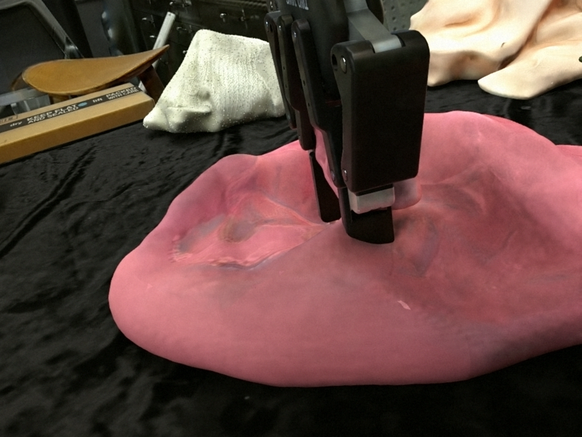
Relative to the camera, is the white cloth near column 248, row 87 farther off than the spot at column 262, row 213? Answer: yes
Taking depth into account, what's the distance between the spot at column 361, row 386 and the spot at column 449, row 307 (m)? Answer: 0.049 metres
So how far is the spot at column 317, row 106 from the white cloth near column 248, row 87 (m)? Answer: 0.347 metres
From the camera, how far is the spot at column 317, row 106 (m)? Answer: 0.235 metres
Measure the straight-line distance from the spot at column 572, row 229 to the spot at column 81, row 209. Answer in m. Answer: 0.344 metres
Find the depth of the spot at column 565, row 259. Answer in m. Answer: 0.267 metres
